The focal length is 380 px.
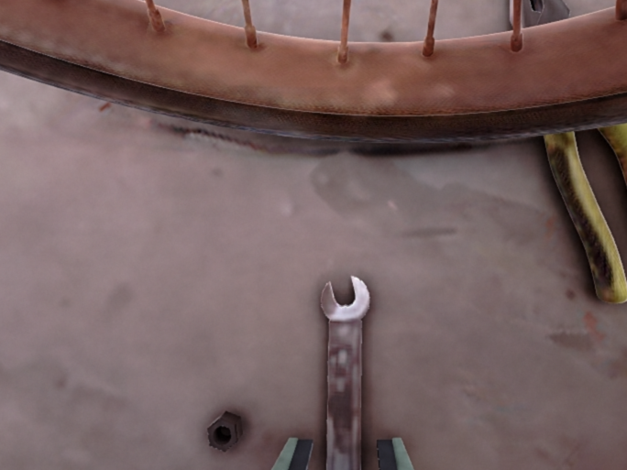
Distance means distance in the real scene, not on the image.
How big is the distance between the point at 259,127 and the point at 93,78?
2.84 inches

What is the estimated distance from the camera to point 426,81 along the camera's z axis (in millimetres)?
156

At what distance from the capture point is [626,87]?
0.424 ft

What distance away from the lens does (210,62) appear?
16.6 centimetres

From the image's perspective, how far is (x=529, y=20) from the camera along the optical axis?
0.194 meters

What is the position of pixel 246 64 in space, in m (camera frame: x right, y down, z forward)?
(-0.028, -0.076, 0.167)

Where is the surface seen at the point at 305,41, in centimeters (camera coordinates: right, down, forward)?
(-0.3, -9.1, 17.4)

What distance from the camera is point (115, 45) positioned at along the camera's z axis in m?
0.161

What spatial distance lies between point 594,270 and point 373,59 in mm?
163

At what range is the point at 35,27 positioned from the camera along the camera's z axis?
0.509ft

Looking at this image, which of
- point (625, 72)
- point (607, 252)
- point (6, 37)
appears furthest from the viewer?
point (607, 252)

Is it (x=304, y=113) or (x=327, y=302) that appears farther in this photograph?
(x=327, y=302)

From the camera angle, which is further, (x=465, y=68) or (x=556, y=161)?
(x=556, y=161)

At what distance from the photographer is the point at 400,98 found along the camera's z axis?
160mm

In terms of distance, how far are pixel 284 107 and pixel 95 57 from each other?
0.078m

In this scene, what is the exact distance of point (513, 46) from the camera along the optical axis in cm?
14.0

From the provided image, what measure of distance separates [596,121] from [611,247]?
0.241ft
